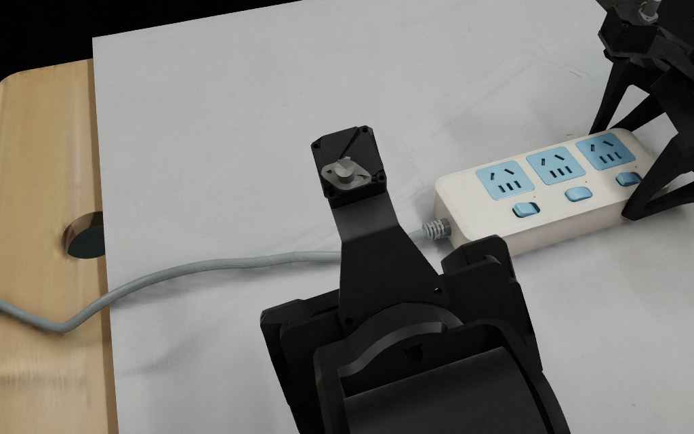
Q1. Depth-wise, the spot at (x=111, y=418) or the spot at (x=100, y=234): which comes first? Format: JSON
A1. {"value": "spot at (x=111, y=418)"}

Q2. Depth-wise, the white power strip located at (x=465, y=206) or the spot at (x=64, y=45): which comes first? Format: JSON
A2. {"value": "white power strip located at (x=465, y=206)"}

Q3. Depth-wise, the spot at (x=101, y=403) or the spot at (x=339, y=378): which comes first? Format: JSON
A3. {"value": "spot at (x=339, y=378)"}

Q4. What's the camera's distance to the spot at (x=408, y=285)? (Unit: cm) Roughly is fine. Format: JSON
A4. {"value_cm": 33}

Q5. What distance separates the white power strip located at (x=465, y=206) from the spot at (x=339, y=378)? (Unit: cm) Roughly is fine. Format: JSON
A5. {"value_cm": 29}

